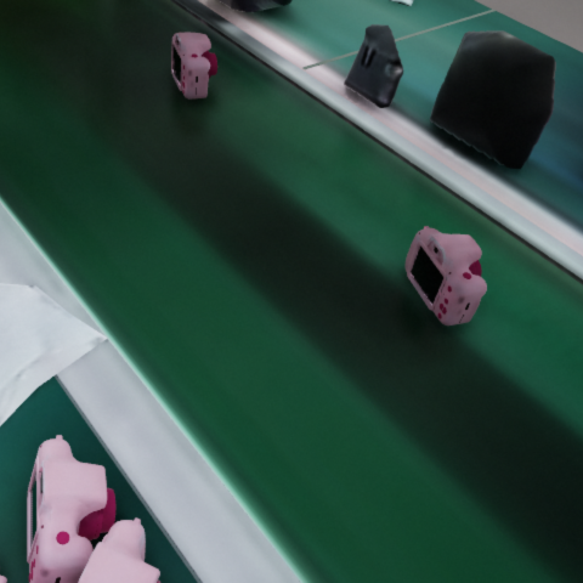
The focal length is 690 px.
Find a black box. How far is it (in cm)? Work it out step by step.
Location: (488, 64)
Edge pixels: (470, 145), (524, 42)
Span in the image = sqrt((524 - 470)^2 + (145 - 42)^2) = 116 px
True span ≈ 12.1 cm
Depth = focal length * true span / span in the image = 690 * 12.1 / 116 = 72.0 cm
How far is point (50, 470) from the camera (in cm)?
39.6
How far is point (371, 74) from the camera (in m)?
0.819
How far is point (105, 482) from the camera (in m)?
0.405
